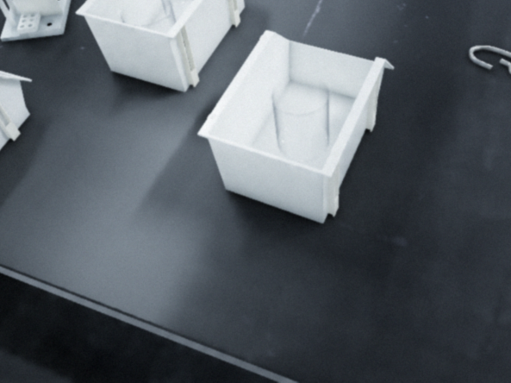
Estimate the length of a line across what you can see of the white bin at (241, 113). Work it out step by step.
Real size: about 17.6 cm
Edge pixels: (223, 95), (359, 143)
Apparent size = sqrt((359 - 223)^2 + (143 - 95)^2) = 144 px
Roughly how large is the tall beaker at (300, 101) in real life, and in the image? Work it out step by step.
Real size: about 11.3 cm
Edge pixels: (300, 69), (300, 161)
Apparent size = 161 - 69 = 92 px
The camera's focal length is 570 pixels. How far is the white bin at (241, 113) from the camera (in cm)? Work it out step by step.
Depth = focal length * real size / apparent size = 570 * 17.6 / 144 = 69.7 cm
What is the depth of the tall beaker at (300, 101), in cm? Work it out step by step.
Depth = focal length * real size / apparent size = 570 * 11.3 / 92 = 70.0 cm
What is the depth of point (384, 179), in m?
0.682
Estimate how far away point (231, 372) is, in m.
1.315
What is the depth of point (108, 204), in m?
0.695
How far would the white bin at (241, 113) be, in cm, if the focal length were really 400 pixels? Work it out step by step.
Depth = focal length * real size / apparent size = 400 * 17.6 / 144 = 48.9 cm
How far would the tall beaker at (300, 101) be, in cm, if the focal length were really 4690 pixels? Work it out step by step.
Depth = focal length * real size / apparent size = 4690 * 11.3 / 92 = 576.1 cm
